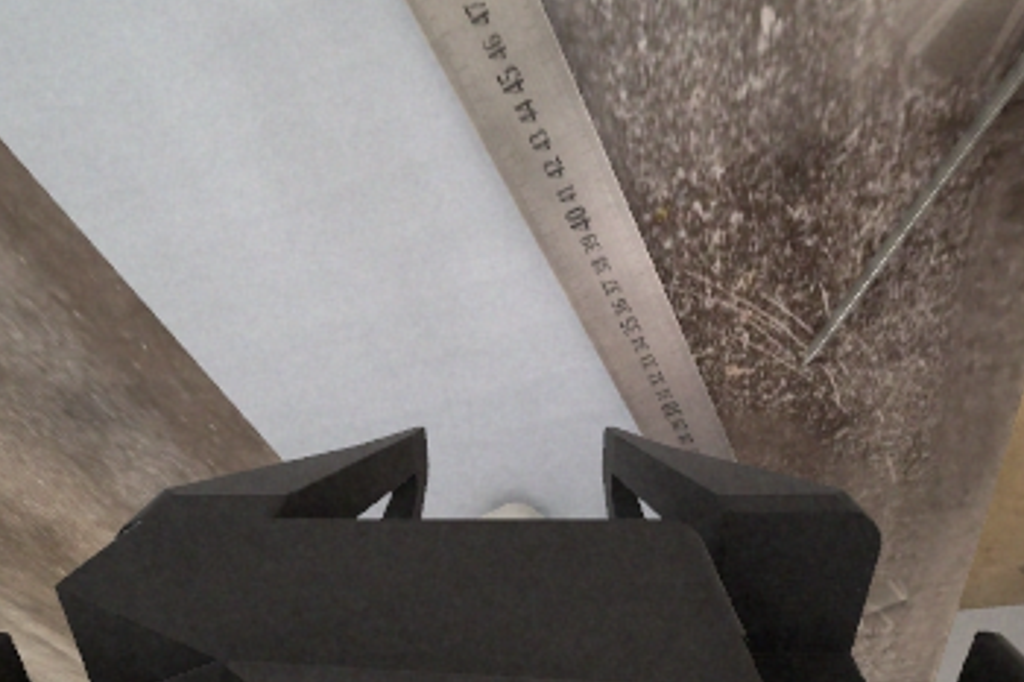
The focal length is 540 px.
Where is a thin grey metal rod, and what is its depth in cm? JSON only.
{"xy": [955, 159], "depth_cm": 17.4}
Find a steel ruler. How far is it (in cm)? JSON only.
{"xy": [457, 13], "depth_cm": 15.7}
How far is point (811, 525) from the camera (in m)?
0.07
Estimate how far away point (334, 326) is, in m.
0.23
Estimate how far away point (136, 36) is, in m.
0.17
